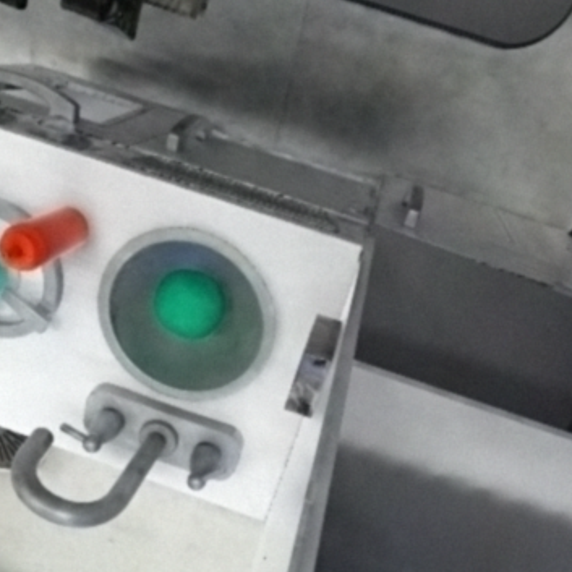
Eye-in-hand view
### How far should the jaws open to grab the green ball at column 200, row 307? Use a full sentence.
For the green ball at column 200, row 307, the width is 0.07 meters.

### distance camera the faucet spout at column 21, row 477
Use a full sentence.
The camera is separated from the faucet spout at column 21, row 477 by 0.49 meters.

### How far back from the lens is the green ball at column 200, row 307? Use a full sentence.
The distance from the camera to the green ball at column 200, row 307 is 0.56 meters.

